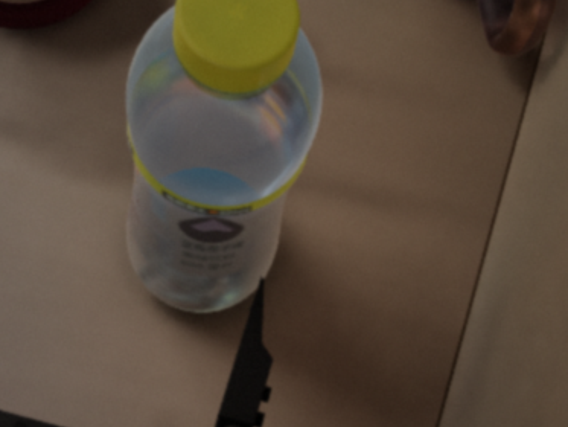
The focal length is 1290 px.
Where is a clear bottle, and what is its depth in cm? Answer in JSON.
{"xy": [198, 136], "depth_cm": 43.4}
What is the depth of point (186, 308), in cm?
60.4
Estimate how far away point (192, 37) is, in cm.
40.2
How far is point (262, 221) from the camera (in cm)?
51.8
